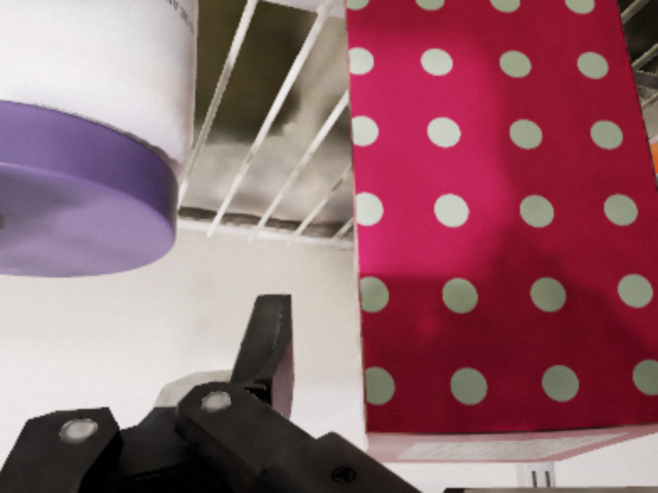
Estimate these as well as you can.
Between point (620, 466) and the pink box at (571, 280), what's the distance, in centimetres?
45.5

How far apart are point (14, 219) and point (379, 254) in real space, point to point, in centimetres?
11.0

Find the depth of the pink box at (571, 280). Use centimetres.
15.1

Who's farther from the camera here, point (349, 404) or point (532, 280)?
point (349, 404)

Please identify which of point (39, 243) and point (594, 473) is nearest the camera.
point (39, 243)

Determine whether point (14, 219) or point (620, 466) is closer to the camera.
point (14, 219)

the camera and point (379, 254) less than 40 cm apart?
Yes

Estimate the true distance between point (594, 473) and point (532, 280). Use centimetres.
44.3

